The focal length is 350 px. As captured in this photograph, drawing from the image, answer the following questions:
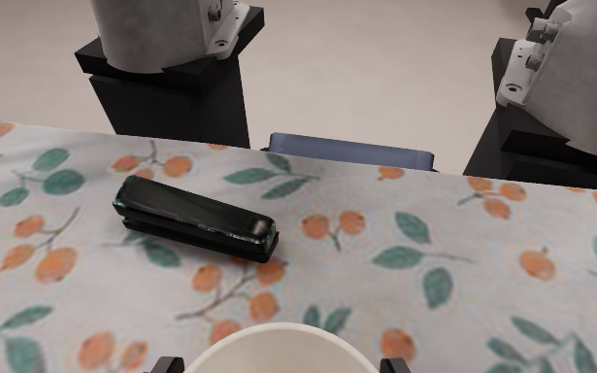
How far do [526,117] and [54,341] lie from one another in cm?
43.2

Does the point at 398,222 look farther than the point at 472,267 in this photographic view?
Yes

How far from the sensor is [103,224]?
28.0 cm

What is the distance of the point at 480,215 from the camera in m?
0.287

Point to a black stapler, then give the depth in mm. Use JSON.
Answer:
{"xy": [188, 227], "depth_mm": 238}

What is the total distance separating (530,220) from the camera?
28.3cm

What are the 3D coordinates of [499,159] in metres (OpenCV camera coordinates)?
(0.224, -0.029, 0.389)

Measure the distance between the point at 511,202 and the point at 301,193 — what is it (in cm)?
18.0

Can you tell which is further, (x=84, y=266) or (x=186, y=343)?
(x=84, y=266)

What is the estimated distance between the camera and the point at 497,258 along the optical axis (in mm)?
258

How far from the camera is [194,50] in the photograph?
0.415 meters

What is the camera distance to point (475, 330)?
0.725ft

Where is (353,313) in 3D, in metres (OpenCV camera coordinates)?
(0.037, 0.085, 0.229)

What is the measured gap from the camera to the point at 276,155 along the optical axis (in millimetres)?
337

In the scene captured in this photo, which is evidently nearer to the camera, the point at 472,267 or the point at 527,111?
the point at 472,267

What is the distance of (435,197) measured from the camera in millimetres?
300

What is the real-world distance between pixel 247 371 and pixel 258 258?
12.1cm

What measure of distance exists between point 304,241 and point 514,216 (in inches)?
6.91
